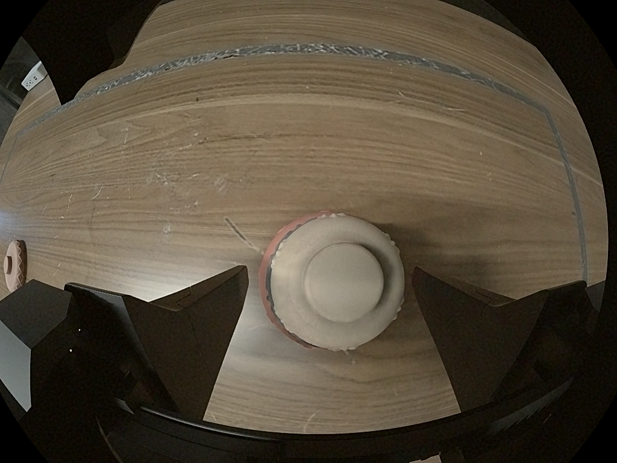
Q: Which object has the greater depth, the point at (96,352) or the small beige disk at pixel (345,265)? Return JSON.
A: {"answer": "small beige disk at pixel (345,265)"}
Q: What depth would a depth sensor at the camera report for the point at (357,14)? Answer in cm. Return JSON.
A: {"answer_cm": 21.9}
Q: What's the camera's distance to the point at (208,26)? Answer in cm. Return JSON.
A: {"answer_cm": 22.1}
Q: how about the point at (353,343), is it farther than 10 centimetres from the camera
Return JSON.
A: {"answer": false}
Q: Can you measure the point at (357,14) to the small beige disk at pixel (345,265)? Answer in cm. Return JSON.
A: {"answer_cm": 33.3}
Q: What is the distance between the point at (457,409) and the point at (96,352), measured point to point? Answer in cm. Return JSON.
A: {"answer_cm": 22.1}
